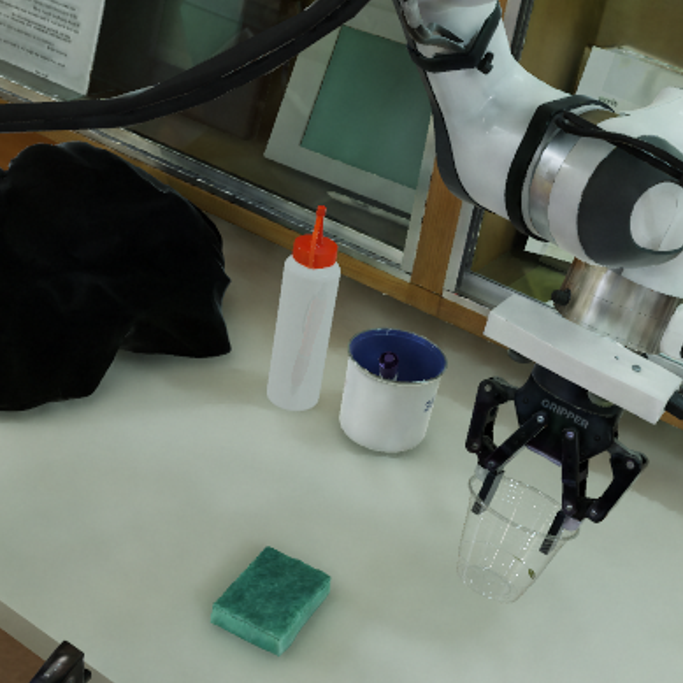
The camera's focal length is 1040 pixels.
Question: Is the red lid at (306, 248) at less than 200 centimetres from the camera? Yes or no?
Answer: Yes.

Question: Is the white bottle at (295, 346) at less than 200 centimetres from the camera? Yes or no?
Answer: Yes.

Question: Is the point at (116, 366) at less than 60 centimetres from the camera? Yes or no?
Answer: No.

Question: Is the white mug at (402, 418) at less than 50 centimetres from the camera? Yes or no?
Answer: No.

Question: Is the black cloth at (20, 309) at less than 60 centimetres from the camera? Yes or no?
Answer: No.

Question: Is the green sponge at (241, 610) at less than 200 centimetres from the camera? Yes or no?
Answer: Yes.

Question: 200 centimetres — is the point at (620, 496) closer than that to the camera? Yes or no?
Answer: Yes.

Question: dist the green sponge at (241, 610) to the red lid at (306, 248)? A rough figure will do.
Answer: 34 centimetres.

